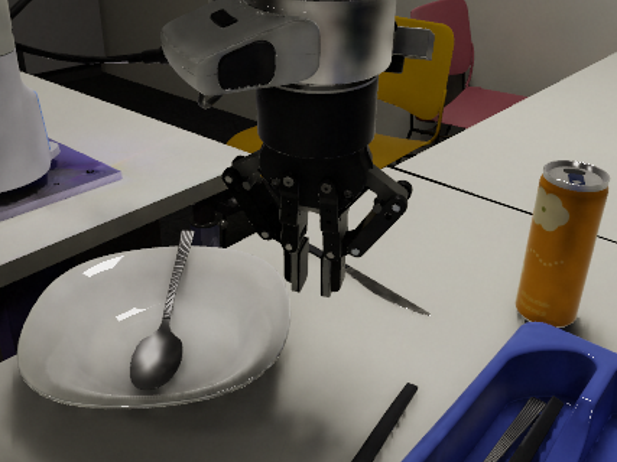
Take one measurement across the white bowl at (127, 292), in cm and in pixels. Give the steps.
True size ≈ 21.0 cm
Edge pixels: (21, 333), (290, 321)
Size in pixels = √((290 − 21)² + (333 − 321)²) = 269 px
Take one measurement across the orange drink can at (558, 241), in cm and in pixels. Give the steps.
True size ≈ 5.6 cm
Edge pixels: (529, 235), (593, 250)
Size in pixels = √((593 − 529)² + (250 − 235)²) = 66 px
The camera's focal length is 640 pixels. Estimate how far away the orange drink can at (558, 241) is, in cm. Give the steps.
Depth = focal length × true size / size in pixels = 640 × 5.6 / 66 = 54.3 cm
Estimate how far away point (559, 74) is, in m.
2.245
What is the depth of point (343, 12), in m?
0.331
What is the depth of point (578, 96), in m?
1.288
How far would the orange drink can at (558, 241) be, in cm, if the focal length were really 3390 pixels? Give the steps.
Depth = focal length × true size / size in pixels = 3390 × 5.6 / 66 = 287.6 cm
